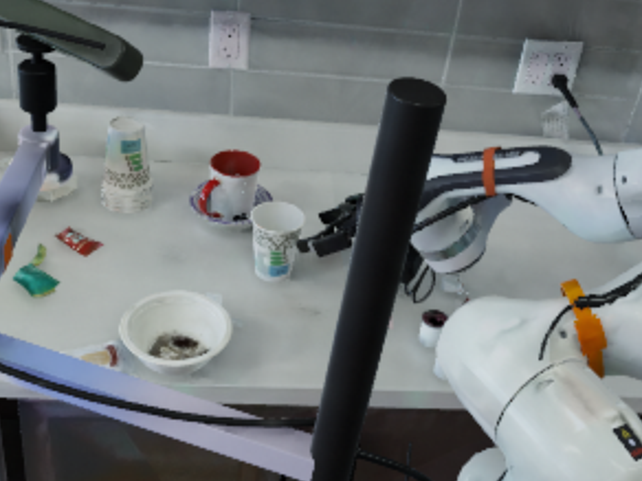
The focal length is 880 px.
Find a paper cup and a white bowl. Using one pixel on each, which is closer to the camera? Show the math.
Paper cup: at (269, 216), depth ≈ 148.1 cm
White bowl: at (170, 321), depth ≈ 134.5 cm
Depths: 134.5 < 148.1
Answer: white bowl
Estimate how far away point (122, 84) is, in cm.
165.2
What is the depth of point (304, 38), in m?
1.64
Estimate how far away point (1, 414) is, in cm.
207.5
